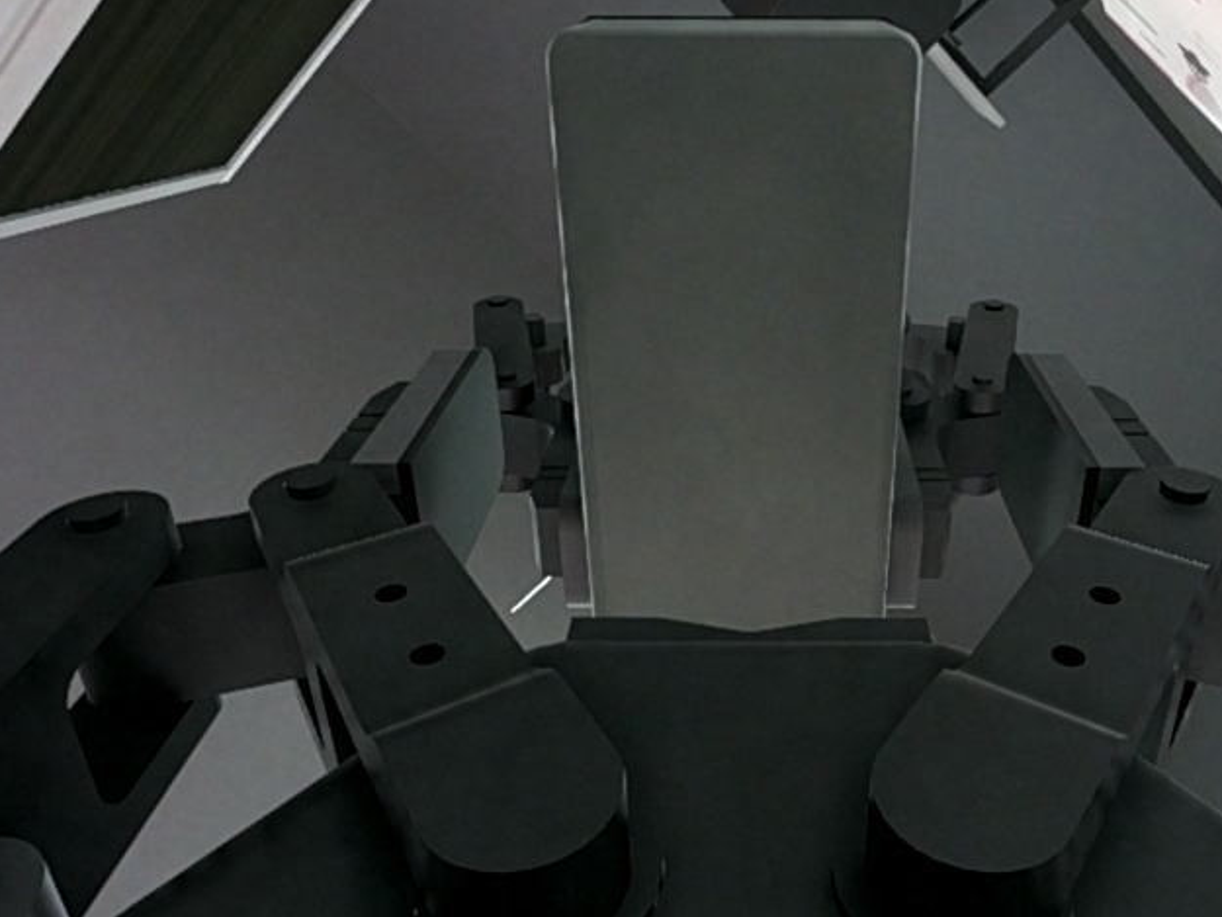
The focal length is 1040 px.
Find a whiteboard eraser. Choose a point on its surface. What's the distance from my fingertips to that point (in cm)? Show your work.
Where the fingertips would meet: pixel (751, 405), depth ~ 15.3 cm
Whiteboard eraser: pixel (761, 128), depth ~ 13.5 cm
Ahead = object depth - fingertip depth = 13.5 - 15.3 = -1.8 cm
Right of the fingertips ~ 0.2 cm
Down from the fingertips ~ -3.6 cm
Total distance = sqrt(ahead**2 + right**2 + down**2) = sqrt((-1.8)**2 + 0.2**2 + (-3.6)**2) = 4.0 cm
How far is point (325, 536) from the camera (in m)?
0.098
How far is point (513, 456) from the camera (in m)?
0.214
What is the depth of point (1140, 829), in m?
0.069
